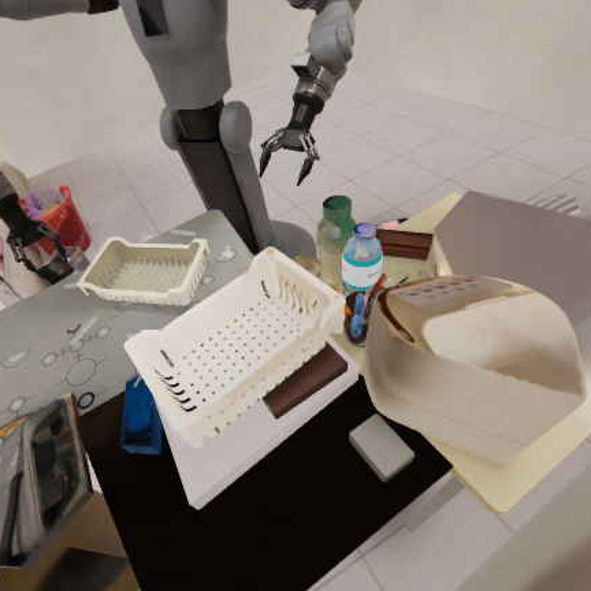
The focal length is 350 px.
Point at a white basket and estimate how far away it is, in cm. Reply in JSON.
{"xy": [229, 361], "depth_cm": 58.8}
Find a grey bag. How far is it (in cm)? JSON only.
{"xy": [11, 484], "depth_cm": 64.0}
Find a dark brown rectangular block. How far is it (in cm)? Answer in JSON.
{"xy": [333, 363], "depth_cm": 59.4}
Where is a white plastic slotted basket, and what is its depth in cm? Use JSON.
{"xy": [199, 246], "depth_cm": 92.2}
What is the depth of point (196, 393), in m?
0.562
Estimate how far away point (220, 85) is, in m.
0.987
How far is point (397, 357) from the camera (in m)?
0.458
